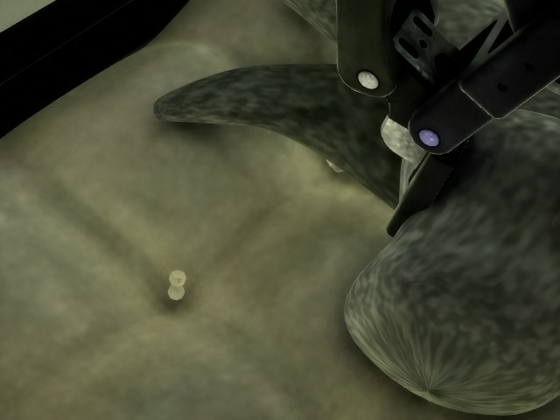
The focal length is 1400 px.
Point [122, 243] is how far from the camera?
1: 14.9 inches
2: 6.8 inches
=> 1
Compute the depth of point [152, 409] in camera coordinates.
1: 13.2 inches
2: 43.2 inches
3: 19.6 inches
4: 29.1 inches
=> 1
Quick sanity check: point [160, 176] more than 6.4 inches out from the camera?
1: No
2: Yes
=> 2
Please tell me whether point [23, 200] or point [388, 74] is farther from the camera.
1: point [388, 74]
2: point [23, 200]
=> 2
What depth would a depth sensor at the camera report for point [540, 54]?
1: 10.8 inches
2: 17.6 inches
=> 1
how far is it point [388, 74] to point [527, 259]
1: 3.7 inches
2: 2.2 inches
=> 2
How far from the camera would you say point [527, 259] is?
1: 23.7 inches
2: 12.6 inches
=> 2
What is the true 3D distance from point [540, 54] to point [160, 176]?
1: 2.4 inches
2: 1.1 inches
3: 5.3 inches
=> 3
